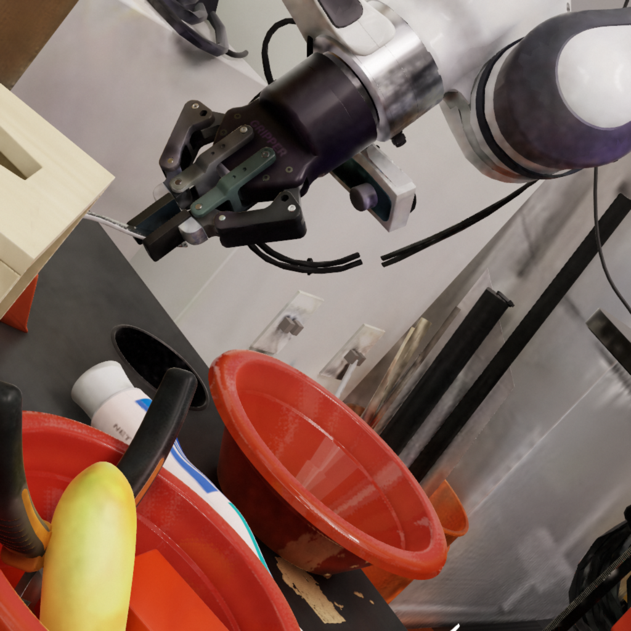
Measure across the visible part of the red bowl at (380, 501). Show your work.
Physical size ≈ 15.4 cm
Opposite edges: (208, 376), (410, 578)
Size in the image = √((410 − 208)² + (578 − 376)²) = 286 px
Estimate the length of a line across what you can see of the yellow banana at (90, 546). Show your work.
Physical size ≈ 3.1 cm
Opposite edges: (48, 543), (134, 551)
Size in the image = √((134 − 48)² + (551 − 543)²) = 86 px
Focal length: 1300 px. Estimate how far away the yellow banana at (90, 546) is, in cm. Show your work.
Distance from the camera = focal length × physical size ÷ size in the image = 1300 × 3.1 ÷ 86 = 46.9 cm
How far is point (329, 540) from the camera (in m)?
0.691
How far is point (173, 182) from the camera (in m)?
0.878
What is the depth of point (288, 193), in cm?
85.9
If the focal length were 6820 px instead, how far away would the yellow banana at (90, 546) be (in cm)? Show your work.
Distance from the camera = focal length × physical size ÷ size in the image = 6820 × 3.1 ÷ 86 = 245.8 cm
